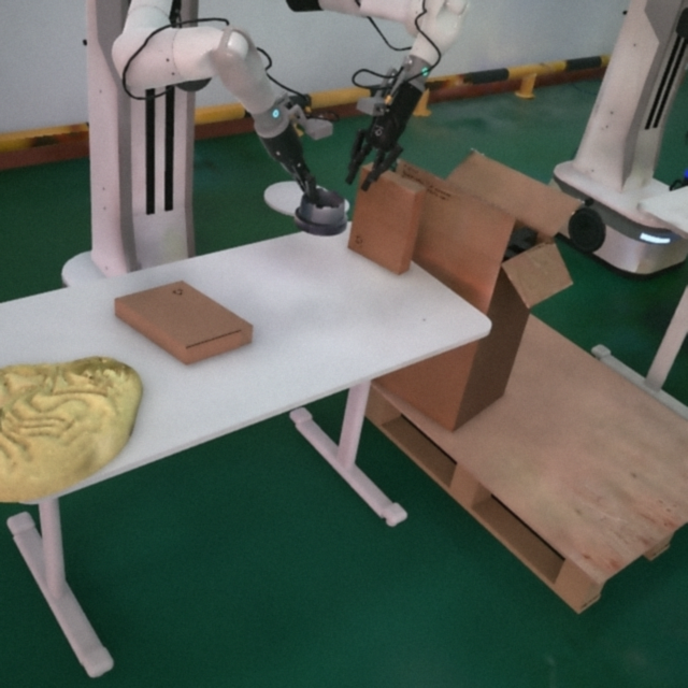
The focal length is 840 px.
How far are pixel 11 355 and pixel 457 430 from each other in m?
1.34

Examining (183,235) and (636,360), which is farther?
(636,360)

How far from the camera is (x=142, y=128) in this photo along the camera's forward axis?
92.43 inches

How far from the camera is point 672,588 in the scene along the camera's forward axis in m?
2.40

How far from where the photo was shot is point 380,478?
2.59 meters

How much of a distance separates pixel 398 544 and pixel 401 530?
0.05 meters

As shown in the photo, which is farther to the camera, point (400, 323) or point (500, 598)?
point (500, 598)

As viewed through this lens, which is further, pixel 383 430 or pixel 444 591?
pixel 383 430

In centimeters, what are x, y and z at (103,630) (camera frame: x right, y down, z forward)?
(-58.3, 69.5, 204.7)

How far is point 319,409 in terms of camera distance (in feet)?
9.25

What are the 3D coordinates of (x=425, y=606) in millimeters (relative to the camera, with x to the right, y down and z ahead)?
(215, 696, 2234)

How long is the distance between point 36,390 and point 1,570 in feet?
2.64

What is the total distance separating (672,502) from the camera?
244.9 centimetres

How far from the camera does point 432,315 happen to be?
82.40 inches

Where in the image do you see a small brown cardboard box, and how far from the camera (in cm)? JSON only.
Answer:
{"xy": [387, 218], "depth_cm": 216.9}

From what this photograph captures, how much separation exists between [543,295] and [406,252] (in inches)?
15.61

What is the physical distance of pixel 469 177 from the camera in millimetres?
2576

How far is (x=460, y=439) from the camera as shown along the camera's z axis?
2.54 m
